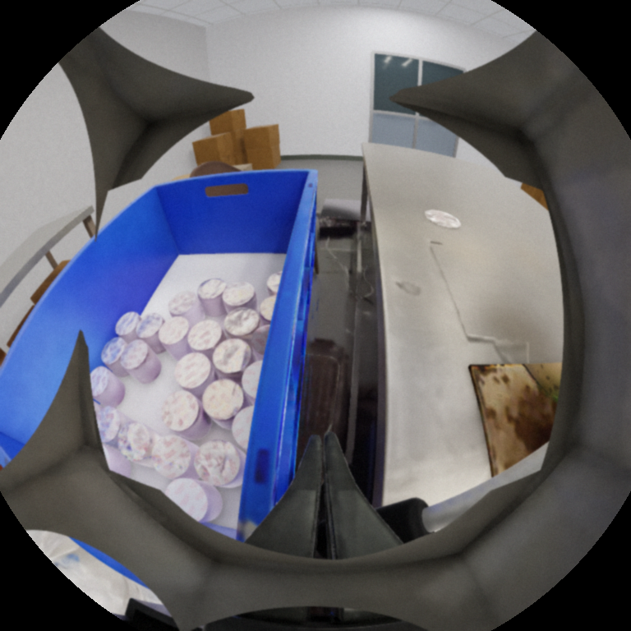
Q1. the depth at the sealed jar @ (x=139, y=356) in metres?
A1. 0.346

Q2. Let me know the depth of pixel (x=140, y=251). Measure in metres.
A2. 0.462

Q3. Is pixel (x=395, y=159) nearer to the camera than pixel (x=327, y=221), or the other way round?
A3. pixel (x=395, y=159)

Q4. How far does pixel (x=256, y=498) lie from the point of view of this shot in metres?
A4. 0.113

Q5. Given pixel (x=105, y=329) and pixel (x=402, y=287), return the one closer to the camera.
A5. pixel (x=402, y=287)

